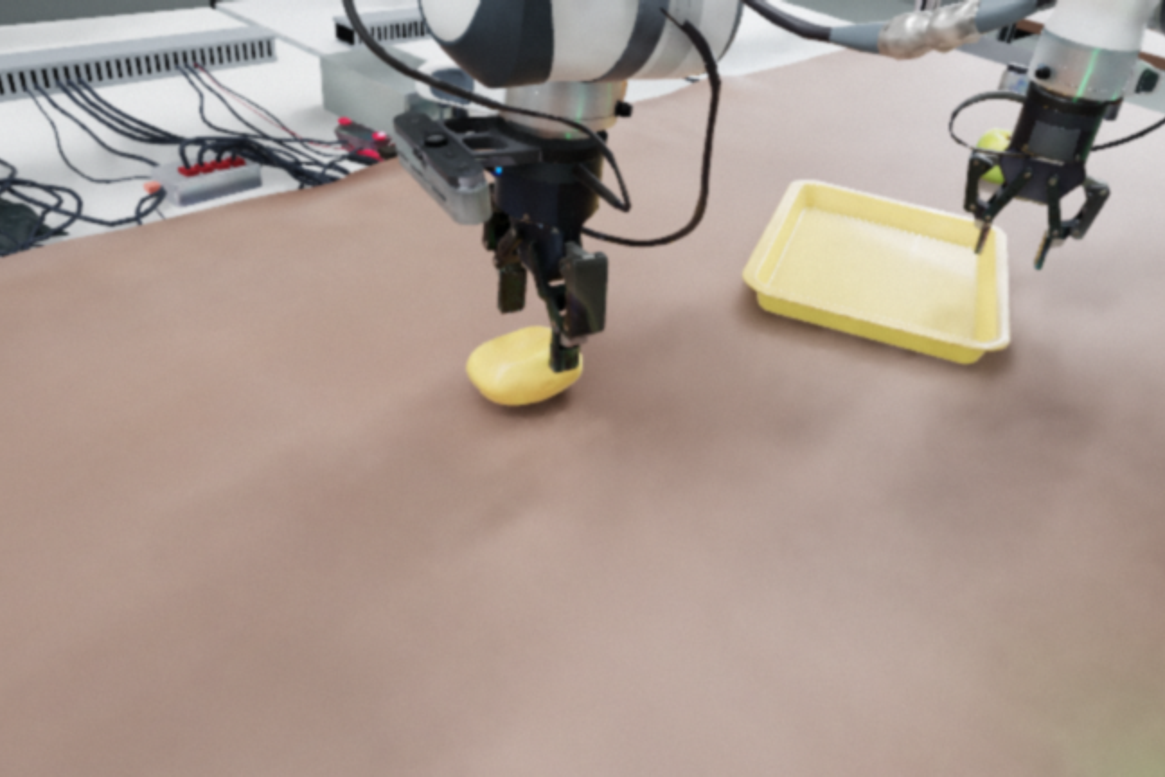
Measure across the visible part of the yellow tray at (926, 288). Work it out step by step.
Physical size ≈ 26.4 cm
Edges: (760, 239), (1008, 300)
Size in the image = √((1008 − 760)² + (300 − 239)²) = 255 px
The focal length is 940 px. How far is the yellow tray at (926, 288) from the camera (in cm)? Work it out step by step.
Distance from the camera = focal length × physical size ÷ size in the image = 940 × 26.4 ÷ 255 = 97.3 cm
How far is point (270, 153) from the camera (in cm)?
101.2
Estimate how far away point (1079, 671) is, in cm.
60.4
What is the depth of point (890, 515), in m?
0.706
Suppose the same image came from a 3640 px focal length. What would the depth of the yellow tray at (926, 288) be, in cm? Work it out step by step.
Distance from the camera = focal length × physical size ÷ size in the image = 3640 × 26.4 ÷ 255 = 376.8 cm
